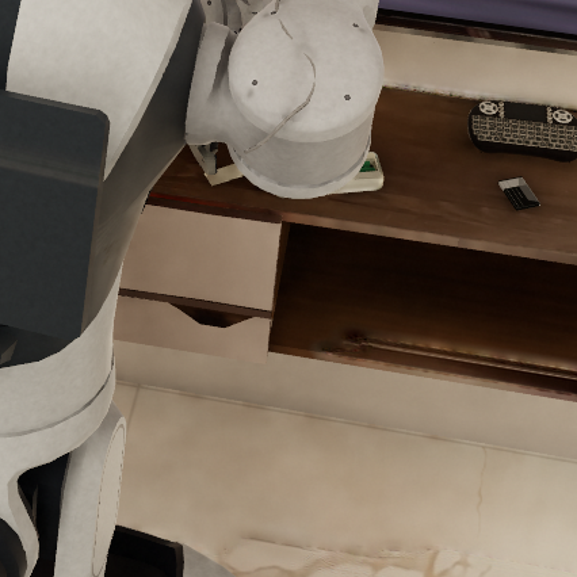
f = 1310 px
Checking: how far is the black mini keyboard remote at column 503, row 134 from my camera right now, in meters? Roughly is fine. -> Roughly 1.7 m.
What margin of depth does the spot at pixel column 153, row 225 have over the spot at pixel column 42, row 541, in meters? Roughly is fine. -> Roughly 0.4 m.
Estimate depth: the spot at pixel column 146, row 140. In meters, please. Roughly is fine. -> Roughly 0.9 m.
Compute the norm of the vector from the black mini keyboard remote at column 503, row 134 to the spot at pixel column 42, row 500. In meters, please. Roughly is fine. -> Roughly 0.8 m.
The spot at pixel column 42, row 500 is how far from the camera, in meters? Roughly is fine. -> Roughly 1.2 m.
